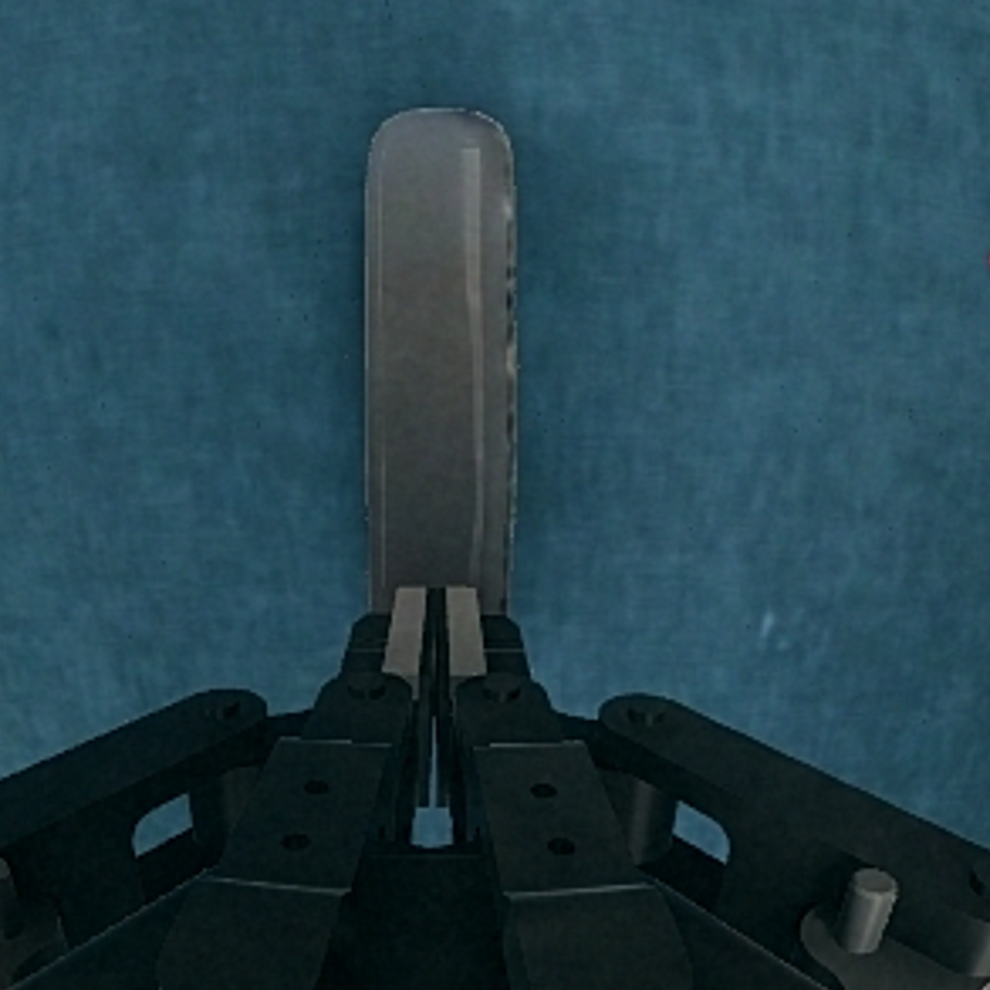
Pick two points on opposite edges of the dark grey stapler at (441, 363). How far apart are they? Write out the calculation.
Physical size ≈ 2.7 cm
Endpoints: (365, 363), (516, 363)
Apparent size = 516 − 365 = 151 px
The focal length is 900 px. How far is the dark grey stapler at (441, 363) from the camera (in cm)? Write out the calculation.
Depth = focal length × physical size ÷ apparent size = 900 × 2.7 ÷ 151 = 16.1 cm
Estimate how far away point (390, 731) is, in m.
0.10
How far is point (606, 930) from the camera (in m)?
0.06
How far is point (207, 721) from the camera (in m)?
0.11
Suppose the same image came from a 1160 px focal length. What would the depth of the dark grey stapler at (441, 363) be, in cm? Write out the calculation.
Depth = focal length × physical size ÷ apparent size = 1160 × 2.7 ÷ 151 = 20.7 cm
